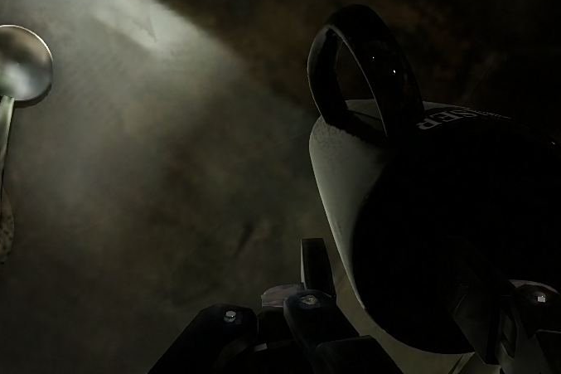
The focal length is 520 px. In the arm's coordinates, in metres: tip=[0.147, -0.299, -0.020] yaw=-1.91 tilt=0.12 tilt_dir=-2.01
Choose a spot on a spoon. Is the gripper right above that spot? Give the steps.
Spoon: at (9, 50)
Going straight down, the gripper lands at: (340, 208)
Offset right in the image ≈ -0.161 m
Offset up in the image ≈ 0.064 m
Image right, in the arm's axes = (cos(yaw), sin(yaw)) = (cos(-1.91), sin(-1.91)) = (-0.333, -0.943)
Image up, in the arm's axes = (-sin(yaw), cos(yaw)) = (0.943, -0.333)
Move = offset right * image right + offset up * image up = -0.161 * (-0.333, -0.943) + 0.064 * (0.943, -0.333) = (0.114, 0.131) m
Goal = tip + move = (0.147, -0.299) + (0.114, 0.131) = (0.261, -0.168) m
Distance to move = sqrt(0.114^2 + 0.131^2) = 0.174 m
Lined up (within 0.02 m)? 0.174 >= 0.02, so no
